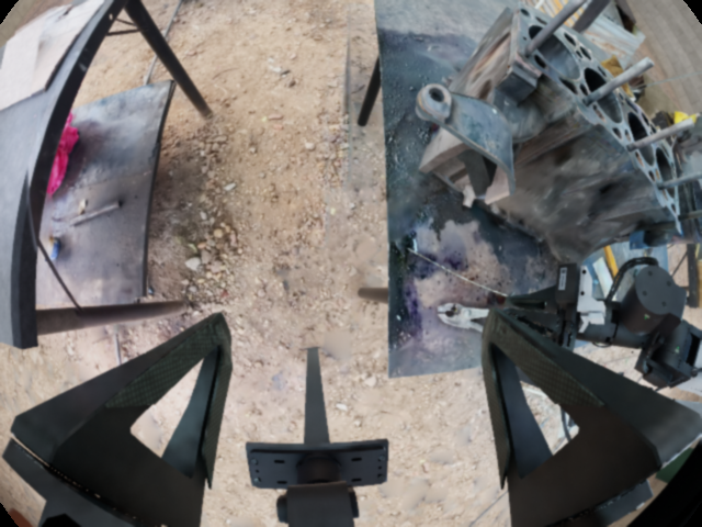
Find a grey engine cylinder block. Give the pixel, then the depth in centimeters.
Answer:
(536, 108), 22.4 centimeters

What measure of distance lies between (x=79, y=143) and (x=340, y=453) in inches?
57.47

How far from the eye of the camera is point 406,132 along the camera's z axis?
424 millimetres

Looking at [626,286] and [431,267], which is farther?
[626,286]

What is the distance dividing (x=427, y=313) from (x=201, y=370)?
356 millimetres

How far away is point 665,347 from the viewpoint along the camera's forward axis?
0.618 ft

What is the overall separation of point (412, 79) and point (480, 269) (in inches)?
13.59

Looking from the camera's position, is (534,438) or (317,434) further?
(317,434)

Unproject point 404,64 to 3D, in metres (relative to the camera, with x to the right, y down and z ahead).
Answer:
(0.096, -0.359, 0.437)

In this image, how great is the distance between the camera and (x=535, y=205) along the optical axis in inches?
14.85

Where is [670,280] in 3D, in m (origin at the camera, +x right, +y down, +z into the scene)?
(0.329, 0.017, 0.170)

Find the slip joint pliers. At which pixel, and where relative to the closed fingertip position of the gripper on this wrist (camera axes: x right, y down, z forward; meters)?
(462,321), offset (0.163, 0.062, 0.303)

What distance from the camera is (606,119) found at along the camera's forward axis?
7.81 inches

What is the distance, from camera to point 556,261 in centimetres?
43.3

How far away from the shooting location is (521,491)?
0.059 meters

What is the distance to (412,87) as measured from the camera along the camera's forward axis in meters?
0.435

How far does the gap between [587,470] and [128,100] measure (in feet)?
4.761

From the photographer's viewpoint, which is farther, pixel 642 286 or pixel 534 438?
pixel 642 286

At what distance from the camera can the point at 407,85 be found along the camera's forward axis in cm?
43.3
